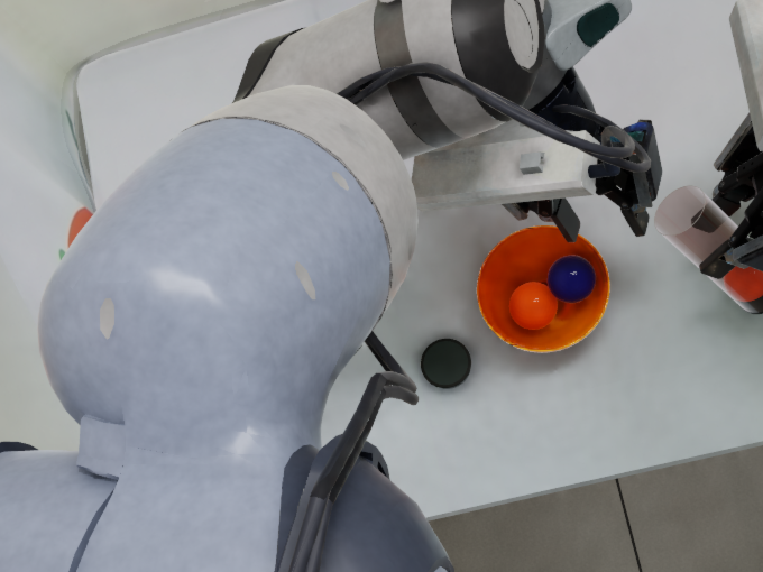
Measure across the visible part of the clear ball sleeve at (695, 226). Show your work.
Actual size ≈ 5.8 cm
Edges: (666, 197), (716, 248)
Size in pixels = sqrt((716 - 666)^2 + (248 - 197)^2) = 71 px
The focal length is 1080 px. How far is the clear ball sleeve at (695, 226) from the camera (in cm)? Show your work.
Distance = focal length * actual size / size in pixels = 1080 * 5.8 / 71 = 88.2 cm
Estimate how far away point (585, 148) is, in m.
0.514
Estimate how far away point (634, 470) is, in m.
0.943
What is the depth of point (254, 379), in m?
0.343
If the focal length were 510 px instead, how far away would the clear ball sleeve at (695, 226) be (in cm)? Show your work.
Distance = focal length * actual size / size in pixels = 510 * 5.8 / 71 = 41.7 cm
